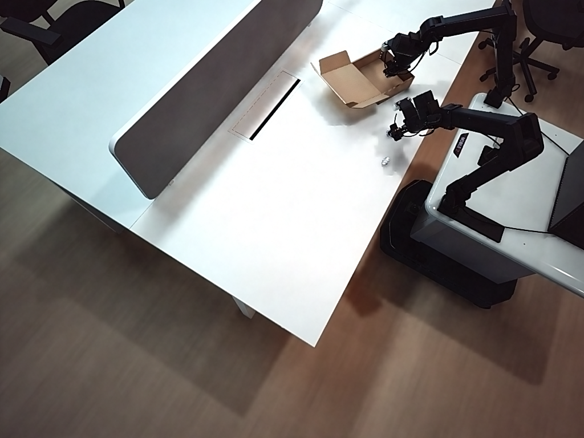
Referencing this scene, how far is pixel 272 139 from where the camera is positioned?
48.02 inches

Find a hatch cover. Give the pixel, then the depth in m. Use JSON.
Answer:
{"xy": [284, 81], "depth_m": 1.333}

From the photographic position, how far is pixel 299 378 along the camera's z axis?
62.43 inches

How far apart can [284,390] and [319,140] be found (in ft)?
3.959

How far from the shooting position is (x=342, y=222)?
111.1 cm

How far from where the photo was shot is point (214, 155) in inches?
46.13

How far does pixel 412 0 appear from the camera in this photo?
1604 mm

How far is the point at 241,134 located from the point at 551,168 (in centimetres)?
124.8

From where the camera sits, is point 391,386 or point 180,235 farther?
point 391,386

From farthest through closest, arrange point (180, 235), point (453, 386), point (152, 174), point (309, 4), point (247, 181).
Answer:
point (453, 386), point (309, 4), point (247, 181), point (180, 235), point (152, 174)

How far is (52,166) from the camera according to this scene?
1103mm

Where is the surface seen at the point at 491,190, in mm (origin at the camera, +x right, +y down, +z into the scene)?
(765, -108, 1212)

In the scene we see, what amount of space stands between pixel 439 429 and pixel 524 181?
1233 mm

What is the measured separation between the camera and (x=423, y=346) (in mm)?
1692

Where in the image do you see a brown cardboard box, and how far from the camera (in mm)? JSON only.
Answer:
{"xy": [341, 73], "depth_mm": 1281}

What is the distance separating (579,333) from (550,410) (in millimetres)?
474

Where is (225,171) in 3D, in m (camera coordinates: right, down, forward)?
(-0.242, -0.173, 1.151)

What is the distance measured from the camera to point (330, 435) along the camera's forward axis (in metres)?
1.505
